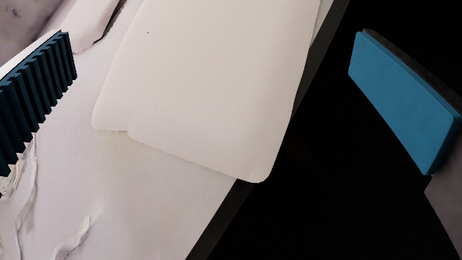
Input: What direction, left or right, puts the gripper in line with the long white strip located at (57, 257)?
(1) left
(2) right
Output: 1
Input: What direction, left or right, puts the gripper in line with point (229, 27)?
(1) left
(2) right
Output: 2
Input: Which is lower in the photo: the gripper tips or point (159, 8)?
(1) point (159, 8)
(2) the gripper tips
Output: 2
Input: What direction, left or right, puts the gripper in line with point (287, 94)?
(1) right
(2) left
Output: 1
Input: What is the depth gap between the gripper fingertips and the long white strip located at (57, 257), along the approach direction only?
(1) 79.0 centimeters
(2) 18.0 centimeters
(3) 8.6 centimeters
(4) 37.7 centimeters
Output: 3
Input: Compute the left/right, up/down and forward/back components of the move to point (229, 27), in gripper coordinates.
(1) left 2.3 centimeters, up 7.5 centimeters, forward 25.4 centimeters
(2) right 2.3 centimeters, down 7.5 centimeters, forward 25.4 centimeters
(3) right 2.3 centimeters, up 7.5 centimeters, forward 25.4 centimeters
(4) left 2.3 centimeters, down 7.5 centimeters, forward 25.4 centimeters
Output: 2
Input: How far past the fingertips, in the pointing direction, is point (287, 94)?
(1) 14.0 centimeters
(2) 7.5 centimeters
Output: 1
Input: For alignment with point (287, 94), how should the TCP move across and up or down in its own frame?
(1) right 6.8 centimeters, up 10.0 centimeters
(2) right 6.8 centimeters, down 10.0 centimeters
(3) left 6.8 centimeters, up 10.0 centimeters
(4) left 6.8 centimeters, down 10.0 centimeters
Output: 2
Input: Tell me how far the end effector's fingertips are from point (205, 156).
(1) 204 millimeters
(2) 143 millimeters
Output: 1
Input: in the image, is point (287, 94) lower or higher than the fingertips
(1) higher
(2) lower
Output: 2
